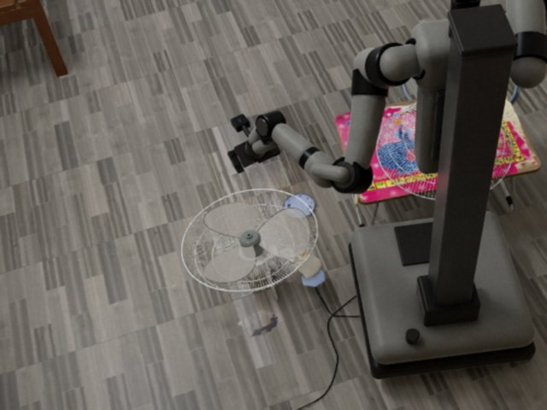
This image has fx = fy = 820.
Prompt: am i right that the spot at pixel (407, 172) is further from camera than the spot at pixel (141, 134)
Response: nope

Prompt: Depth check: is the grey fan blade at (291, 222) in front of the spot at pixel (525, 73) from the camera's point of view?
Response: nope

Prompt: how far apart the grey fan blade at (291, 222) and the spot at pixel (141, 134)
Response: Approximately 0.93 m.

